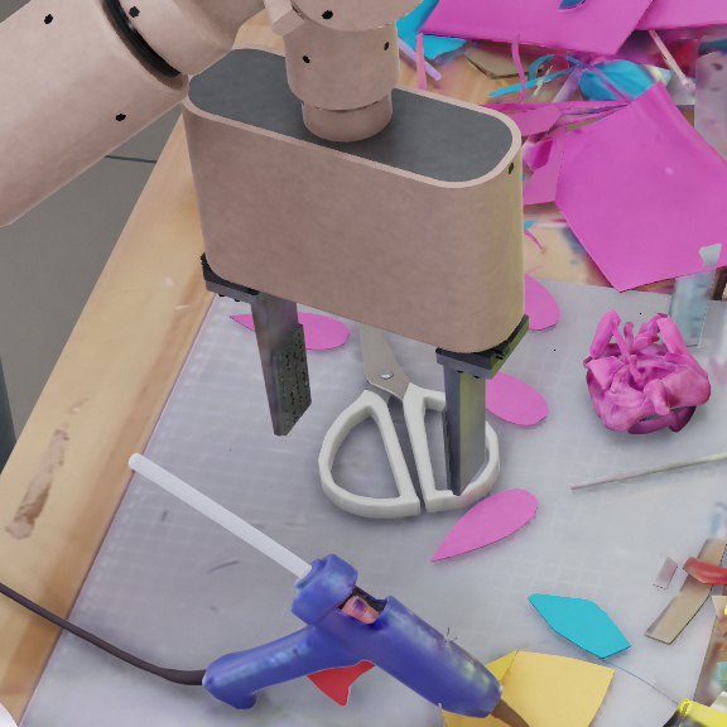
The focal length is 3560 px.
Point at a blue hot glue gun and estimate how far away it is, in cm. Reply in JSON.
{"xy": [333, 658], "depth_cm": 158.4}
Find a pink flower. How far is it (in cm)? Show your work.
Pixel: (615, 374)
Edge pixels: (587, 371), (706, 371)
Size in the image = 706 − 587 = 119 px
Real size ≈ 6.0 cm
Depth = focal length × real size ÷ size in the image = 3560 × 6.0 ÷ 119 = 179.5 cm
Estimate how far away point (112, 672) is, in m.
1.660
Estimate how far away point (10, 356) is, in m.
2.972
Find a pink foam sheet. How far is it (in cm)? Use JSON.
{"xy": [692, 200], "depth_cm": 186.8}
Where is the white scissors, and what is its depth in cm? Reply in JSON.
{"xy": [386, 386], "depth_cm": 177.7}
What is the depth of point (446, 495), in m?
1.710
